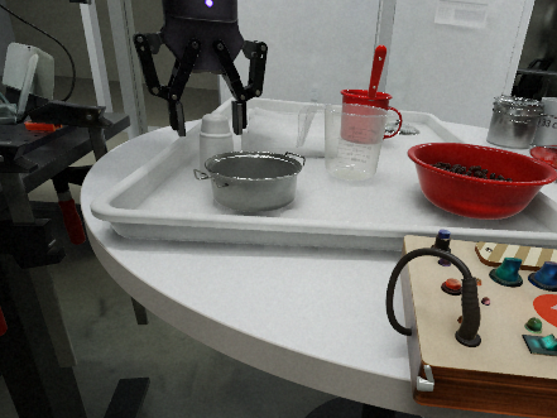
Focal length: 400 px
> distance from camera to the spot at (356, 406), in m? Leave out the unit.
1.029
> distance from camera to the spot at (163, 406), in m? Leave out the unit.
1.085
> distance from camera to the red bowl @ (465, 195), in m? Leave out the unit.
0.380
